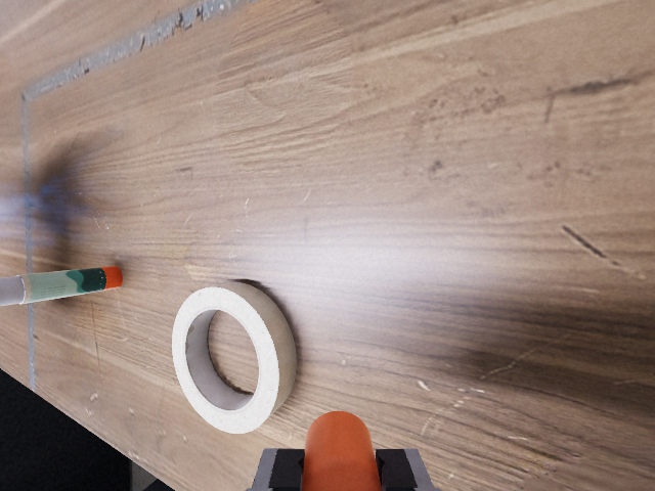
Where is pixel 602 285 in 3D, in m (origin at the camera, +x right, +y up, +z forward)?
(0.132, -0.019, 0.129)

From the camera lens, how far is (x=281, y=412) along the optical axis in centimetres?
21.5

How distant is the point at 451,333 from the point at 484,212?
0.073 metres

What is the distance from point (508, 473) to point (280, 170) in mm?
236

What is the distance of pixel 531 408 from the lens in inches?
5.62

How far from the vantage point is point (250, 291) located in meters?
0.212

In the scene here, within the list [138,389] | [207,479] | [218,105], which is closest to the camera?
[218,105]

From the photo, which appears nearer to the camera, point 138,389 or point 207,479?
point 207,479

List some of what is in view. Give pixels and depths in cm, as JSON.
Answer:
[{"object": "glue stick", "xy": [53, 285], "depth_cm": 25.3}, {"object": "tape roll", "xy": [265, 319], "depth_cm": 19.3}]

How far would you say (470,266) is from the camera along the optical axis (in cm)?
15.3

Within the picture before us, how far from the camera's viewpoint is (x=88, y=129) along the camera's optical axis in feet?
1.068

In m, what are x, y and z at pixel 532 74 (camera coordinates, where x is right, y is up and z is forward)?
(0.105, 0.088, 0.137)

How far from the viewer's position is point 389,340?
17.5cm

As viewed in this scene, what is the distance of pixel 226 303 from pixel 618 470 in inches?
9.37

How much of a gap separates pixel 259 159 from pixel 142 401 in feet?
0.978

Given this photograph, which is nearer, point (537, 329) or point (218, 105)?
point (537, 329)

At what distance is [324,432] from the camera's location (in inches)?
3.89

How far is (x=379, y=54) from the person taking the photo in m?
0.170
